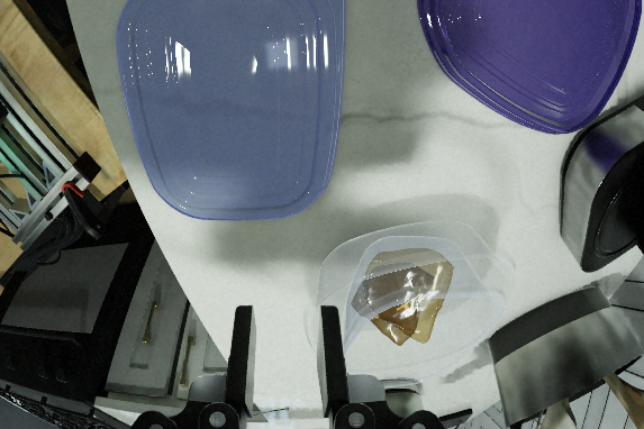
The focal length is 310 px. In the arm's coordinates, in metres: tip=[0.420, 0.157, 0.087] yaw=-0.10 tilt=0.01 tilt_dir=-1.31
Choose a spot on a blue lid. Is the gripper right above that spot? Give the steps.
Blue lid: pixel (243, 98)
Going straight down, the gripper lands at: (287, 179)
Gap right in the picture ≈ -0.023 m
Gap up in the picture ≈ 0.052 m
Picture right, in the arm's axes = (cos(yaw), sin(yaw)) = (cos(-0.10), sin(-0.10)) = (0.995, -0.100)
Picture up, in the arm's axes = (-sin(yaw), cos(yaw)) = (0.100, 0.995)
Move = gap right · picture right + gap up · picture up = -0.023 · (0.995, -0.100) + 0.052 · (0.100, 0.995) = (-0.018, 0.054) m
Goal = tip + move = (0.420, 0.157) + (-0.018, 0.054) = (0.402, 0.211) m
Length of the move = √((-0.018)² + 0.054²) = 0.057 m
Lined up (within 0.02 m)? 0.057 ≥ 0.02, so no
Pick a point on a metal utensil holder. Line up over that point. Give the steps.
Metal utensil holder: pixel (533, 381)
Going straight down, the gripper lands at: (287, 179)
Gap right in the picture ≈ 0.286 m
Gap up in the picture ≈ -0.197 m
Picture right, in the arm's axes = (cos(yaw), sin(yaw)) = (cos(-0.10), sin(-0.10)) = (0.995, -0.100)
Picture up, in the arm's axes = (-sin(yaw), cos(yaw)) = (0.100, 0.995)
Move = gap right · picture right + gap up · picture up = 0.286 · (0.995, -0.100) + (-0.197) · (0.100, 0.995) = (0.265, -0.225) m
Goal = tip + move = (0.420, 0.157) + (0.265, -0.225) = (0.685, -0.068) m
Length of the move = √(0.265² + (-0.225)²) = 0.348 m
Lined up before the move (within 0.02 m)? 0.348 ≥ 0.02, so no
